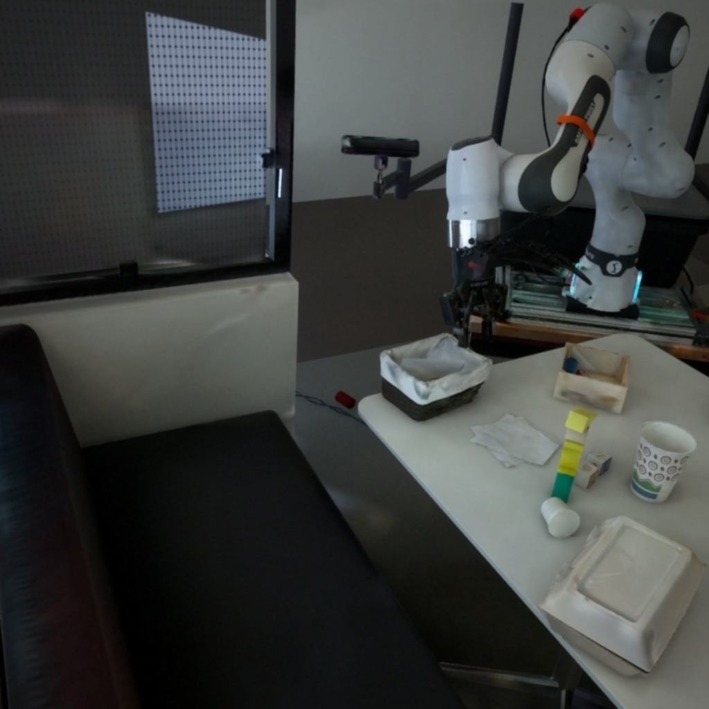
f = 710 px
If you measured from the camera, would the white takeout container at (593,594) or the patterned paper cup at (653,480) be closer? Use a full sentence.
Of the two, the white takeout container at (593,594) and the patterned paper cup at (653,480), the one nearest the camera is the white takeout container.
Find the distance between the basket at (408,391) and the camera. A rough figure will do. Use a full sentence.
The basket at (408,391) has a depth from the camera of 4 feet.
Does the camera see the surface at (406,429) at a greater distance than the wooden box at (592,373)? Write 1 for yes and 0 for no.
0
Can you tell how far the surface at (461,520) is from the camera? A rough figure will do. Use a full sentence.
The camera is separated from the surface at (461,520) by 4 feet.
